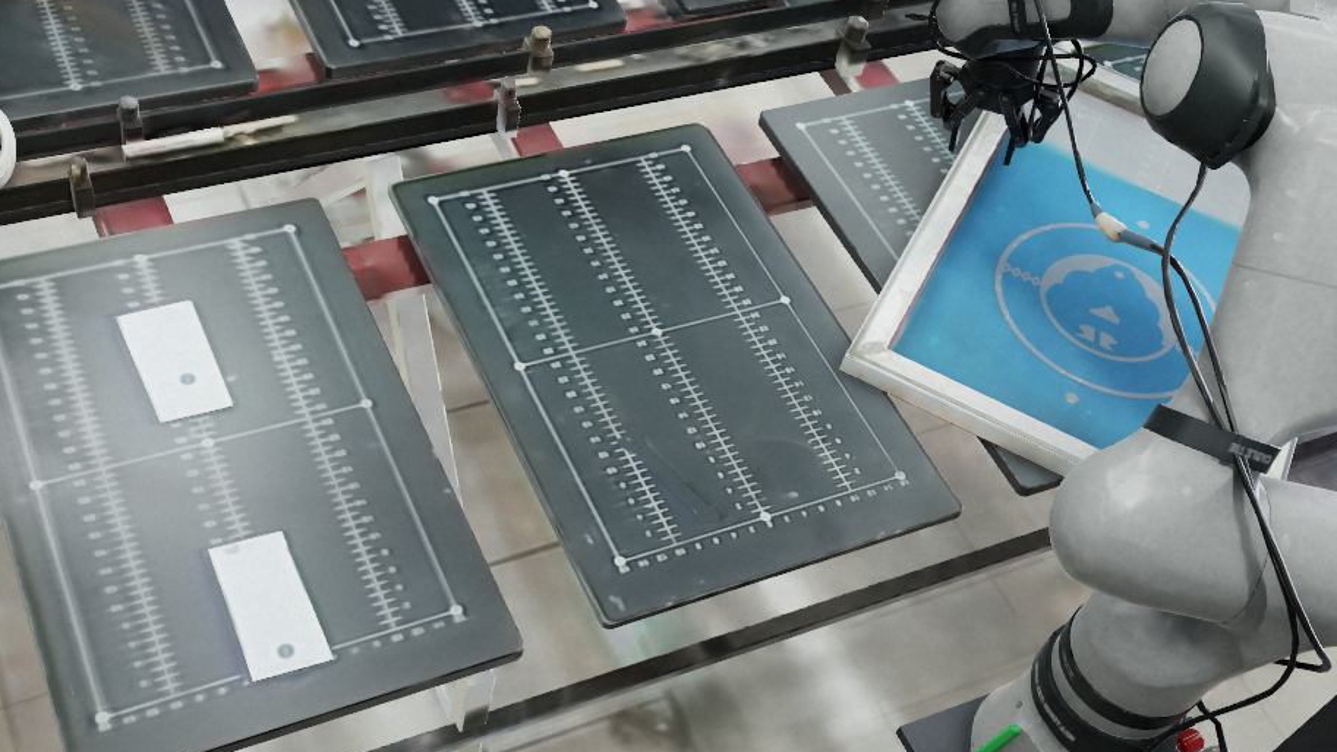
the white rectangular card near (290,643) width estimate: 0.2 feet
